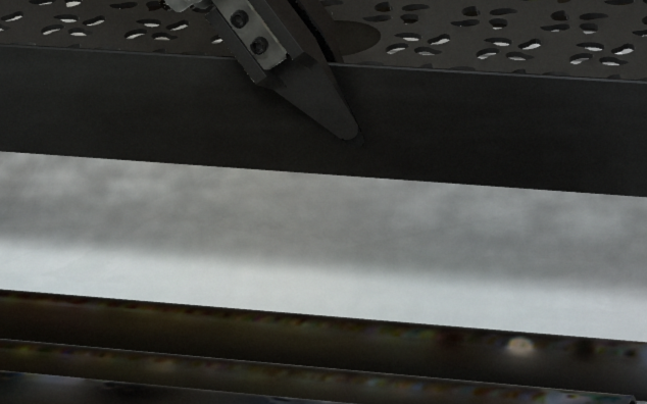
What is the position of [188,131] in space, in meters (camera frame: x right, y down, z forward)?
(-0.042, -0.022, 0.896)

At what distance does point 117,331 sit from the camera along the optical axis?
2.977 ft

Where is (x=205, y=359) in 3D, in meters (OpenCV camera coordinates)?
(-0.036, 0.048, 0.874)

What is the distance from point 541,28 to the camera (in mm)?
986

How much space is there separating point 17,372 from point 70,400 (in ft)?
0.080

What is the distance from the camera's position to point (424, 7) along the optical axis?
1014 millimetres

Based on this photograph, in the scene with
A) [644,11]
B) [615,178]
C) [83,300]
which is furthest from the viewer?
[644,11]

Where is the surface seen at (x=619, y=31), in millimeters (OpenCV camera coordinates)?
(100, -58, 977)

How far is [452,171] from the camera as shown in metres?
0.873

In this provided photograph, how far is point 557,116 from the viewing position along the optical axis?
854 millimetres

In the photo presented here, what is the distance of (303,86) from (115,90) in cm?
6.5

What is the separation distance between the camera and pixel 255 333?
89.3 centimetres

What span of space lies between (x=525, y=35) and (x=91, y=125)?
16.3 centimetres

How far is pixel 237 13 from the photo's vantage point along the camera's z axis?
85.6 cm

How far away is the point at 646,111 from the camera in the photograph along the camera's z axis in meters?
0.844

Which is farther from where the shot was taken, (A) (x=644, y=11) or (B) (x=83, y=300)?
(A) (x=644, y=11)

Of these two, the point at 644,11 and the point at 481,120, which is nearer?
the point at 481,120

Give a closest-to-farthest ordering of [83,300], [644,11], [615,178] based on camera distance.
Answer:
[615,178], [83,300], [644,11]

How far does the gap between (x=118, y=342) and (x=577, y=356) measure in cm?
14.9

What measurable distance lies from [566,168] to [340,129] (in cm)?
7.0

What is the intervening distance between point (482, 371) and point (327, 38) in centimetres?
11.2

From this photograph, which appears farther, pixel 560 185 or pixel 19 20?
pixel 19 20

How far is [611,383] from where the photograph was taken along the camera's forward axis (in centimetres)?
86.0
